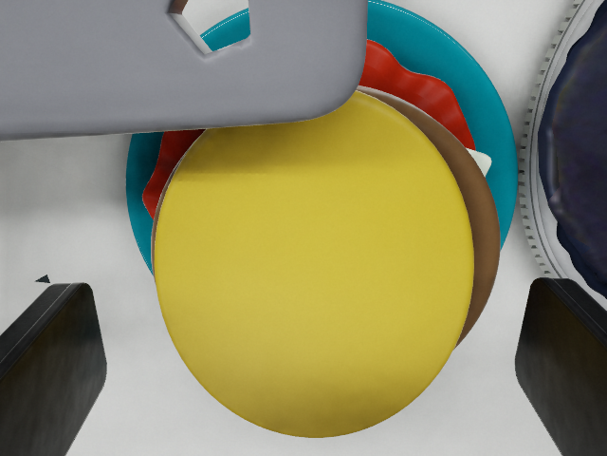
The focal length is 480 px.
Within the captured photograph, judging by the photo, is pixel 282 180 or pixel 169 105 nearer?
pixel 169 105

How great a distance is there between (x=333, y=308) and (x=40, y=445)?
1.98 inches

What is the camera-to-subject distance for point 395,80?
101 mm

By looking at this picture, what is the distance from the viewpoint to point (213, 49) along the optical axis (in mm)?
106

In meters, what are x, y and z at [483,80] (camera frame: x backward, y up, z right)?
(-0.109, 0.034, 0.041)

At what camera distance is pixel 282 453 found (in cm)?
17.1

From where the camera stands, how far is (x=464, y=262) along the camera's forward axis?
0.085m

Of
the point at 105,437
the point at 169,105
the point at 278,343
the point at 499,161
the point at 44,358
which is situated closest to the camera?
the point at 169,105

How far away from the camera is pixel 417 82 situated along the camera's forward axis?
10.2 centimetres

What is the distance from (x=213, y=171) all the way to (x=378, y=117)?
2.8cm

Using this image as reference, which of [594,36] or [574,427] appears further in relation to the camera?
[594,36]

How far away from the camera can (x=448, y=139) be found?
8.3cm

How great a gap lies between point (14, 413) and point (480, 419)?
0.150m

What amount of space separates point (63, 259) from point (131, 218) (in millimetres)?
32

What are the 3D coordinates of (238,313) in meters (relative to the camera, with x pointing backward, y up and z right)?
(-0.089, -0.016, -0.012)

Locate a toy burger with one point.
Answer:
(356, 286)

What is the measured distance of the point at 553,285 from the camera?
77mm

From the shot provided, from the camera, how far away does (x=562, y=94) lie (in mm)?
100
